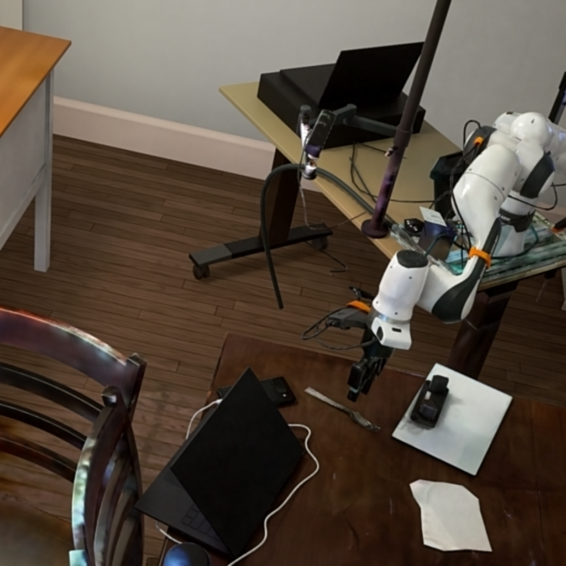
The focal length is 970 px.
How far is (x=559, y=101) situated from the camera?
282.7cm

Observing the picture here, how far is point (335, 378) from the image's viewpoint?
7.566ft

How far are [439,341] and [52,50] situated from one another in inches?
68.76

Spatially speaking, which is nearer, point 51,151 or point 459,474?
point 459,474

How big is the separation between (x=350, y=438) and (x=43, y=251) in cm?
181.4

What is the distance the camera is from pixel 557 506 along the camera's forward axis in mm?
2100

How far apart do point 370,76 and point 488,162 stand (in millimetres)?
1065

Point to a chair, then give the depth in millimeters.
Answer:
[115, 546], 1922 millimeters

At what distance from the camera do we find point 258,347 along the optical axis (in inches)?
92.39

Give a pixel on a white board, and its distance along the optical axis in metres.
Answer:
(451,403), 2.291 metres

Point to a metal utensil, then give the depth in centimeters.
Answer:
(359, 417), 220.7 centimeters

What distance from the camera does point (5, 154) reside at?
2900mm

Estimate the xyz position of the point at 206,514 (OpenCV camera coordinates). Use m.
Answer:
(-0.141, 0.431, 1.812)

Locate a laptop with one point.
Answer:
[223, 474]

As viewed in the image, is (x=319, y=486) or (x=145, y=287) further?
(x=145, y=287)

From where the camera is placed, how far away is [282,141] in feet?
10.147

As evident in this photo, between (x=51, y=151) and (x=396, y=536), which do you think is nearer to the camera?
(x=396, y=536)

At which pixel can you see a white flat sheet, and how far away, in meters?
[455,507], 2.044 meters

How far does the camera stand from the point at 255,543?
1894 millimetres

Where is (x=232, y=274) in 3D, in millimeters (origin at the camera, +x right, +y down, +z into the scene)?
(-196, -31, 3817)

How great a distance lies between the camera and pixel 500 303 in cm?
284.4

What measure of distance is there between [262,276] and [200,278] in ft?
0.854
